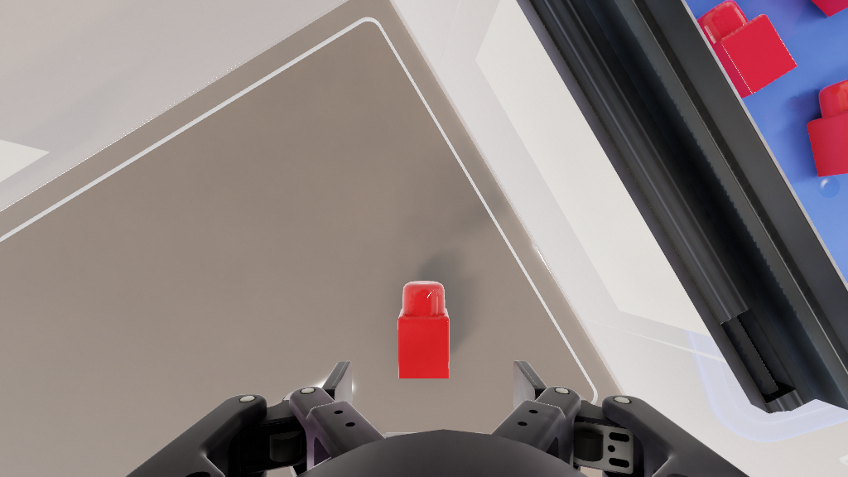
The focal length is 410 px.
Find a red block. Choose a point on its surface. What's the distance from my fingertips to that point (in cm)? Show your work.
Where the fingertips would meet: pixel (431, 376), depth ≈ 19.3 cm
Red block: pixel (427, 312), depth ≈ 25.3 cm
Ahead = object depth - fingertip depth = 25.3 - 19.3 = 6.0 cm
Right of the fingertips ≈ -0.1 cm
Down from the fingertips ≈ -1.9 cm
Straight-line distance = √(ahead² + right² + down²) = √(6.0² + (-0.1)² + (-1.9)²) = 6.3 cm
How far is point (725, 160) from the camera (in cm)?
10.8
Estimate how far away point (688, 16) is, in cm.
10.6
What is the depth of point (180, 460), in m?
0.10
